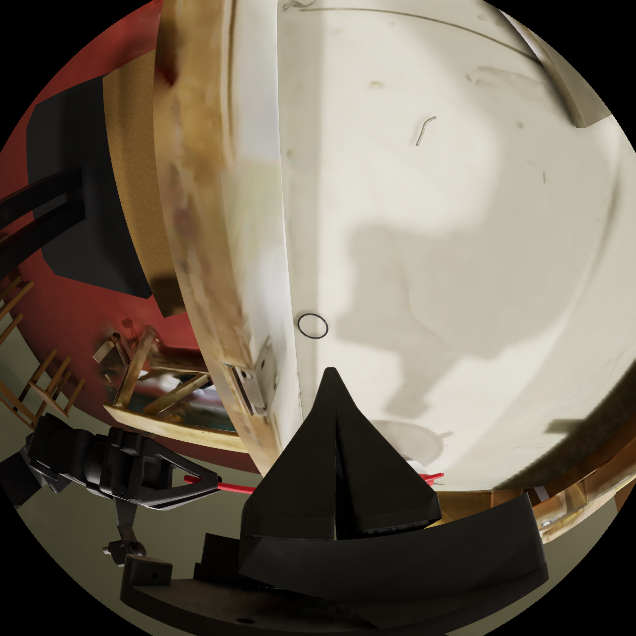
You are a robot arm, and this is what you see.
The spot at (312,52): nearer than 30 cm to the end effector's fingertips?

Yes

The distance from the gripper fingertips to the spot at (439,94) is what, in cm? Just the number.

13.6

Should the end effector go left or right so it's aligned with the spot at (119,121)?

left

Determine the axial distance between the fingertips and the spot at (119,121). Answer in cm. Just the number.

21.3

